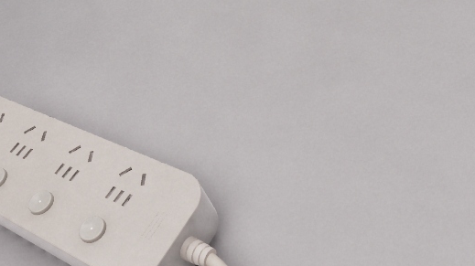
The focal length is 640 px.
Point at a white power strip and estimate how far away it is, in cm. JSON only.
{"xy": [59, 186], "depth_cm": 36.5}
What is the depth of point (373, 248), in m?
0.324
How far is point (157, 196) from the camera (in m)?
0.341
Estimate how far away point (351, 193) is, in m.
0.347
